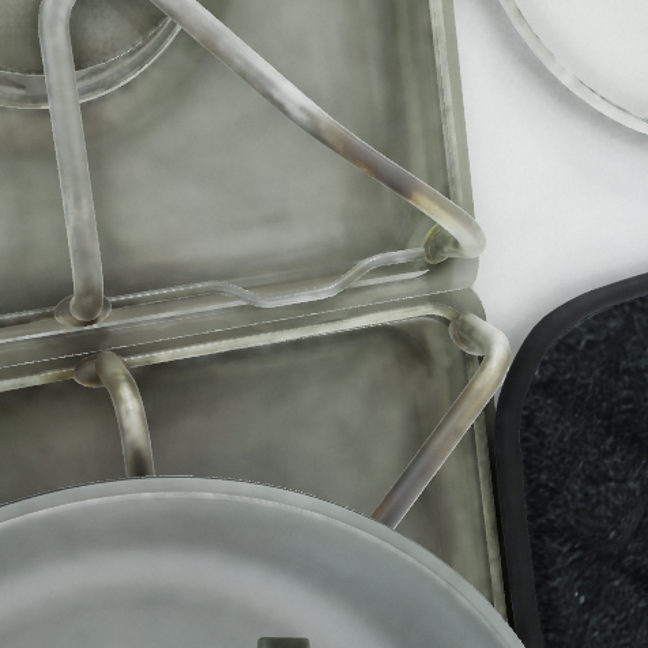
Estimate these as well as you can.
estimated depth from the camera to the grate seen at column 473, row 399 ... 30.6 centimeters
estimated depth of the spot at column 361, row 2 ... 34.3 centimeters
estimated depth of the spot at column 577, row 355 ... 33.5 centimeters
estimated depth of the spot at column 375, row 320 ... 32.9 centimeters
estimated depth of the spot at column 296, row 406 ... 35.0 centimeters
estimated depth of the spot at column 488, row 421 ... 34.7 centimeters
